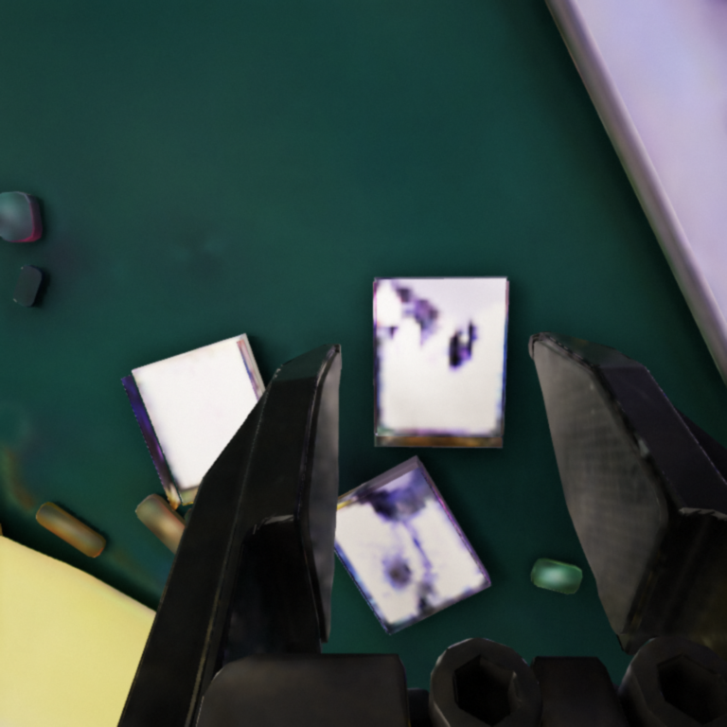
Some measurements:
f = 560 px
Input: How far away from the viewer does the flat rectangular block at x=374, y=532 sit (cm)?
Output: 12.4 centimetres from the camera.
Input: Determine the distance from the flat rectangular block at x=374, y=532 to the spot at pixel x=465, y=0. Measure in cm.
Output: 11.1 centimetres or so.
Input: What depth does the camera see the spot at pixel x=328, y=186 at (cm)?
Output: That's 11.7 centimetres.
Input: Report the depth value at the spot at pixel x=344, y=569. Measure in cm.
Output: The camera is 13.2 centimetres from the spot at pixel x=344, y=569.
Input: distance camera the spot at pixel x=370, y=206
Measure in cm.
Output: Roughly 11.7 centimetres from the viewpoint.
